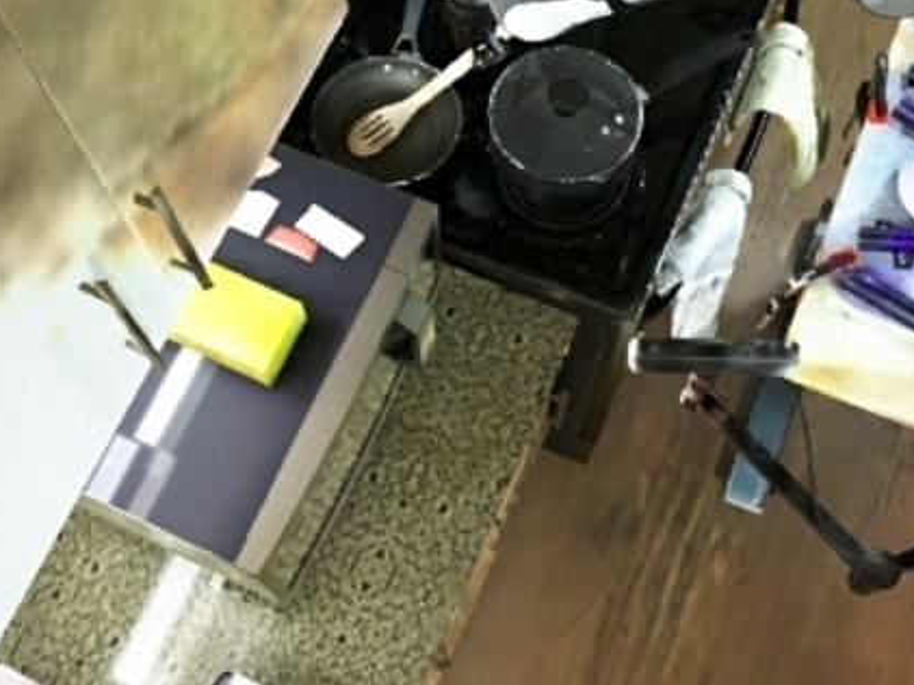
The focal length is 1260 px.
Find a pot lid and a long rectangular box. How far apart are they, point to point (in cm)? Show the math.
Pot lid: at (549, 120), depth ≈ 167.5 cm
Long rectangular box: at (284, 449), depth ≈ 142.4 cm
Gap in the image plane ≈ 51.9 cm
Depth gap = 167.5 - 142.4 = 25.1 cm
Total distance = √(gap in the image plane² + depth gap²) = √(51.9² + 25.1²) = 57.7 cm
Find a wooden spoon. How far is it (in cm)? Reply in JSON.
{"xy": [406, 109], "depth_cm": 179.6}
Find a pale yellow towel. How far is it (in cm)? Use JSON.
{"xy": [791, 96], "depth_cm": 187.6}
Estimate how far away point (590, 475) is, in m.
2.527
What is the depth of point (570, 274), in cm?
172.7
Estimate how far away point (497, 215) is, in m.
1.768
